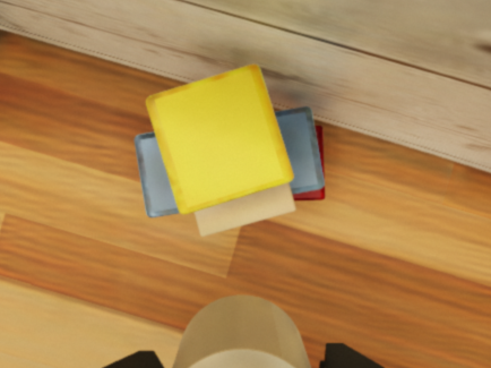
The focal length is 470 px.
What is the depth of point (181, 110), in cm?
11.1
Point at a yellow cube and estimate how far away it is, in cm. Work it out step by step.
Position in the image: (223, 130)
Edge pixels: (201, 80), (237, 197)
Size in the image = sqrt((237 - 201)^2 + (197 - 80)^2) = 122 px
Actual size: about 2.9 cm
Distance from the camera = focal length * actual size / size in the image = 470 * 2.9 / 122 = 11.2 cm
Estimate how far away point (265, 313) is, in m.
0.095
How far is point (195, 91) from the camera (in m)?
0.111
